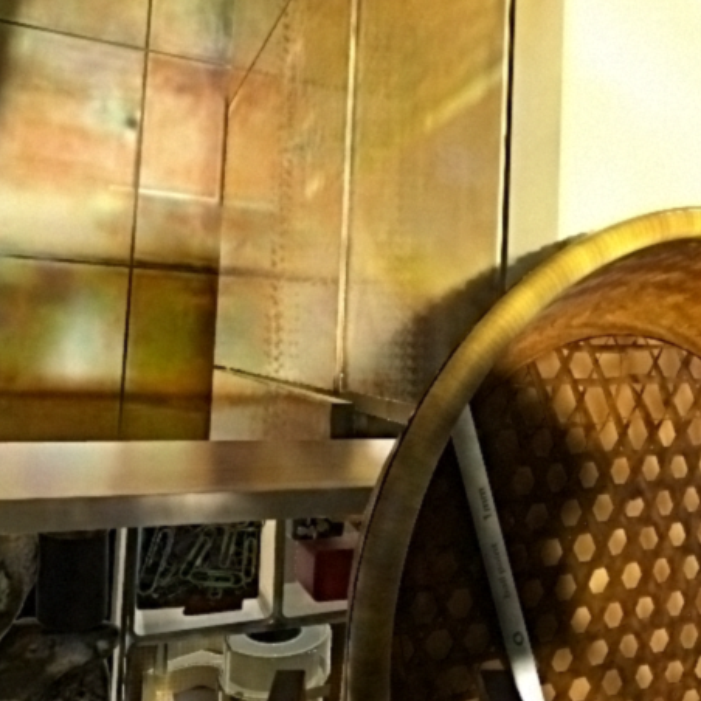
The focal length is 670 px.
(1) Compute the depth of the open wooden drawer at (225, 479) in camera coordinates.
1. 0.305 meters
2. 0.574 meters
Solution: 1
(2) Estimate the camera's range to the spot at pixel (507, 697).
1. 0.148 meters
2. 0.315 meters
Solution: 1
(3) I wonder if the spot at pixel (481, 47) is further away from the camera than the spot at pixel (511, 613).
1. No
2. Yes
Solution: 2
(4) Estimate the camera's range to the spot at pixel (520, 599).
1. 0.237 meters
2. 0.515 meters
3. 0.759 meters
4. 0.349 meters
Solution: 1
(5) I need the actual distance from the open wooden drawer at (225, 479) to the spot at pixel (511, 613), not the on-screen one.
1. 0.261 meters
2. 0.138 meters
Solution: 2
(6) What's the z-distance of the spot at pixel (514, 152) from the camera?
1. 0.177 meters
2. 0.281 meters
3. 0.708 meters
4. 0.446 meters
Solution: 2
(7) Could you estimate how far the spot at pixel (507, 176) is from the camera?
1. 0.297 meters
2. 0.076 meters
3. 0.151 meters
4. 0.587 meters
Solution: 1
